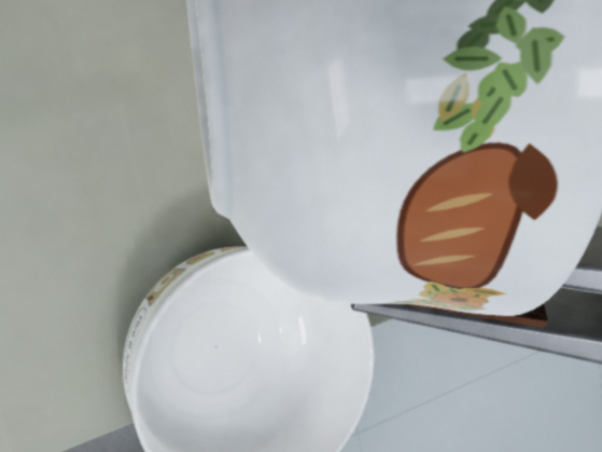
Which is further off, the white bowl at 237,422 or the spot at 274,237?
The white bowl at 237,422.

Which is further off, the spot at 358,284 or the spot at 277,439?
The spot at 277,439.

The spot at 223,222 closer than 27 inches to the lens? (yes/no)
Yes.

